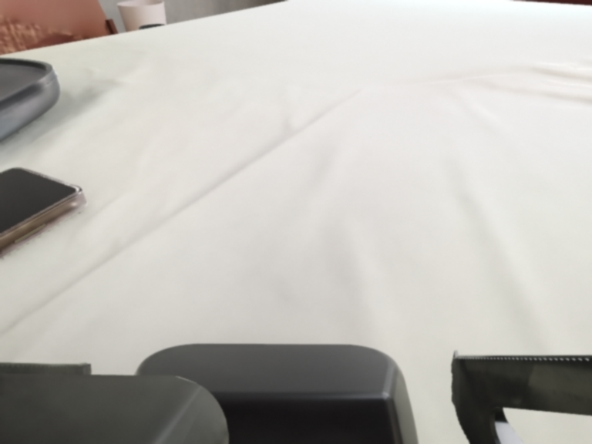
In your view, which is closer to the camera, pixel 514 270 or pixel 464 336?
pixel 464 336

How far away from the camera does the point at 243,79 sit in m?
0.525

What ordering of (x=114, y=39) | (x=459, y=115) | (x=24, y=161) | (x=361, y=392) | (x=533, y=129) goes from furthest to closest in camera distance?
(x=114, y=39), (x=459, y=115), (x=533, y=129), (x=24, y=161), (x=361, y=392)

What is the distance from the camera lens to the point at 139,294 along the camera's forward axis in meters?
0.209

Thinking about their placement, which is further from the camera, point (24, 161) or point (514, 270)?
point (24, 161)

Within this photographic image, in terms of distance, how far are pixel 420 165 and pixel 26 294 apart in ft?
0.974

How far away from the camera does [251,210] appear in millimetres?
273

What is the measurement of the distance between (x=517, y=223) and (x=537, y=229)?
0.040ft

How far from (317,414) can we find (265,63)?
1.921 feet

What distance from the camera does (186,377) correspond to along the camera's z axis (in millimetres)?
102

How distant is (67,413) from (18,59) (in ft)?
1.924

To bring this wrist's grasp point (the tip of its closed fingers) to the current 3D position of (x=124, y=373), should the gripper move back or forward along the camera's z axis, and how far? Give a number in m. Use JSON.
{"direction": "forward", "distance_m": 0.073}

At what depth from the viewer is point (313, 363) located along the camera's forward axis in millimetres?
112

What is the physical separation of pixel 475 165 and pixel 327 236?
6.46 inches

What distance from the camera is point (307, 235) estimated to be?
250 mm

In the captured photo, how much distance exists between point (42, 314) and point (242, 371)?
0.492 feet

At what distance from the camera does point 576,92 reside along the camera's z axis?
0.469 m

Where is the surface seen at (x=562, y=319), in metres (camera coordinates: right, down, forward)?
(0.138, 0.050, 0.195)

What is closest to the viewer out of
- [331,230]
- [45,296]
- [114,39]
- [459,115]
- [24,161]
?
[45,296]

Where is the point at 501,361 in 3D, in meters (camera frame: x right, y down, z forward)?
(0.041, 0.028, 0.076)

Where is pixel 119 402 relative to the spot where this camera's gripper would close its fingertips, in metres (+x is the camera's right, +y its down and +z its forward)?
(-0.004, -0.032, -0.077)

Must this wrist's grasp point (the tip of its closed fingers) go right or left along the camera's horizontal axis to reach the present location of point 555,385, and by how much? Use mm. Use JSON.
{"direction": "right", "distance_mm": 48}

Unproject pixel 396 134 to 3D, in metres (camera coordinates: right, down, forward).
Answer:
(0.101, -0.088, 0.378)

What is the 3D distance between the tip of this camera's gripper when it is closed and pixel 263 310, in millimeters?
102

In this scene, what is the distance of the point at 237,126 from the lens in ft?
1.300

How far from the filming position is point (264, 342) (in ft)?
0.605

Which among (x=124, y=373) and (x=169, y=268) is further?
(x=169, y=268)
